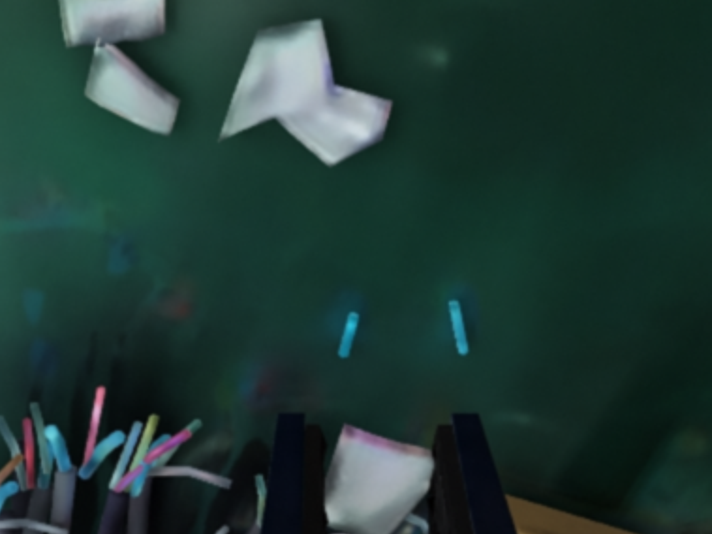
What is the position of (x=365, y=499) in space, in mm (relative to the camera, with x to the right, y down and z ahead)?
(1, 31, 139)

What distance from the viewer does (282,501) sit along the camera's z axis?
0.122 metres

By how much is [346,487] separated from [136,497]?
5.7 centimetres

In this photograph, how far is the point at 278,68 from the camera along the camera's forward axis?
0.169 meters

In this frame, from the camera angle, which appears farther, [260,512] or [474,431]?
[260,512]

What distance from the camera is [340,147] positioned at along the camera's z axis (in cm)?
17.7

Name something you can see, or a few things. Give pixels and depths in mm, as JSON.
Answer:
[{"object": "white scrap", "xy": [380, 491], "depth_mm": 138}]

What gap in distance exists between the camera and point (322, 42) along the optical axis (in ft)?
0.549

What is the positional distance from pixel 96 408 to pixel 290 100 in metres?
0.060

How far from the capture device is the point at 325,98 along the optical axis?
171 millimetres

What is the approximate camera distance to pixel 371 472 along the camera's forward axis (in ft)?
0.450

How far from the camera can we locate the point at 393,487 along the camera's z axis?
13.8 cm

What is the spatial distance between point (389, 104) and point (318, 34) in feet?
0.055

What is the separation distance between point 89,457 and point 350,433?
6.2 cm

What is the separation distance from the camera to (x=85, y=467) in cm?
17.7

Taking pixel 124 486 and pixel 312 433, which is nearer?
pixel 312 433

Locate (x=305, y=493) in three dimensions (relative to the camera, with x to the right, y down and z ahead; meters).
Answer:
(-0.006, 0.027, 0.124)

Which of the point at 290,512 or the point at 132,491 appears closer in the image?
the point at 290,512
